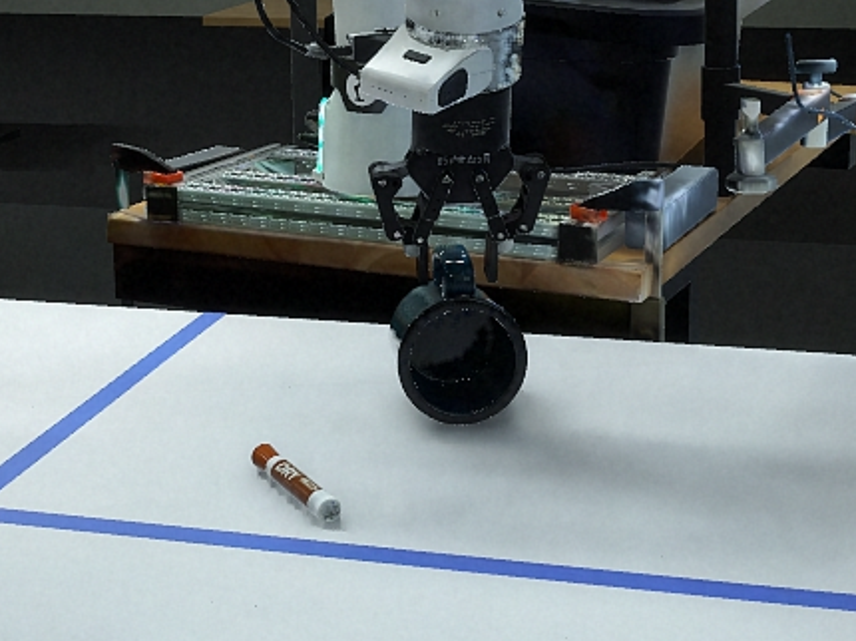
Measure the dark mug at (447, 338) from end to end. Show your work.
Physical size ≈ 12.5 cm
Edge pixels: (414, 290), (497, 411)
Apparent size = √((497 - 414)² + (411 - 290)²) = 147 px
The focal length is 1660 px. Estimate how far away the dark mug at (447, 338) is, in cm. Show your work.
Depth = focal length × physical size / apparent size = 1660 × 12.5 / 147 = 141.2 cm
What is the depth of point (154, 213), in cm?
178.5
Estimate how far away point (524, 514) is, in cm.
114.8
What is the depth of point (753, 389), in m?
1.404
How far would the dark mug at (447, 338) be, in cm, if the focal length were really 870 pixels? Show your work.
Depth = focal length × physical size / apparent size = 870 × 12.5 / 147 = 74.0 cm
